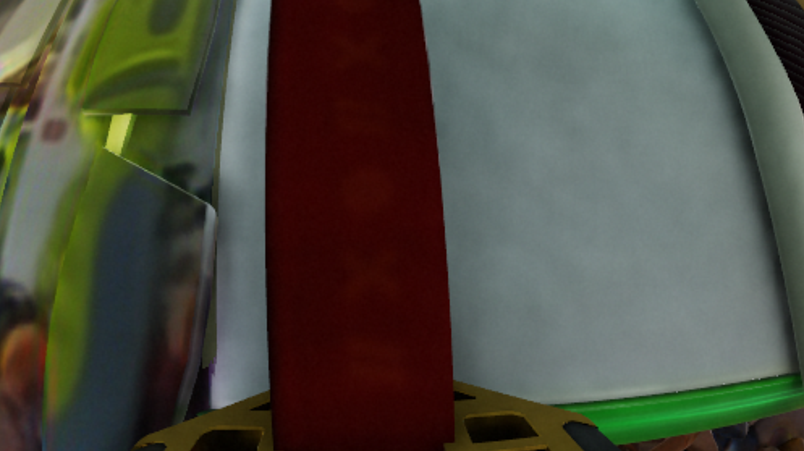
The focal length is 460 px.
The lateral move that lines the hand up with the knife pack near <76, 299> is 74 mm left.
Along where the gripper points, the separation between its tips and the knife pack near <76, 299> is 18 mm.
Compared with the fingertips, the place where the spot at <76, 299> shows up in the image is higher.
